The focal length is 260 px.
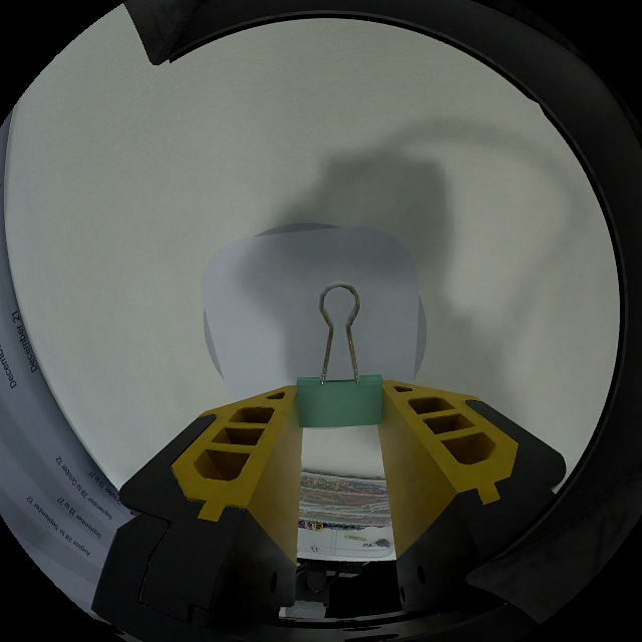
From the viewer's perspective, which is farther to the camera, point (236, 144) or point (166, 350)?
point (166, 350)

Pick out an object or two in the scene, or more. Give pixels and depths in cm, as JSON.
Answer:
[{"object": "mint green binder clip", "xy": [357, 406], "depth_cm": 8.4}]

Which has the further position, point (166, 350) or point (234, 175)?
point (166, 350)

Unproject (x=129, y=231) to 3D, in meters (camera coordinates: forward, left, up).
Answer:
(0.125, 0.121, 0.057)

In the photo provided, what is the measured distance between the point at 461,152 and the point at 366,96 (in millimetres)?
53

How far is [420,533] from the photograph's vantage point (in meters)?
0.042

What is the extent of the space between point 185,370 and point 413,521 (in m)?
0.161

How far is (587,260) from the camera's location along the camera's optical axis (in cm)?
9.8

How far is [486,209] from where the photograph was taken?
10.2cm

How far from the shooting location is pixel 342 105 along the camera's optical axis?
0.092 meters

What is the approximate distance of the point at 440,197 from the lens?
10.3 cm

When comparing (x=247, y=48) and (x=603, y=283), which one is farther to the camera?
(x=603, y=283)

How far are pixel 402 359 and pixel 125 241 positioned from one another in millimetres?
186

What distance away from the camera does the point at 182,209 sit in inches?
4.64

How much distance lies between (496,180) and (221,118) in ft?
0.470

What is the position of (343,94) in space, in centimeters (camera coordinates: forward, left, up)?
(8.9, -1.1, 10.7)

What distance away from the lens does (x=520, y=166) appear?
0.292 feet

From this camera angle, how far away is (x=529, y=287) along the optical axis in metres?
0.112
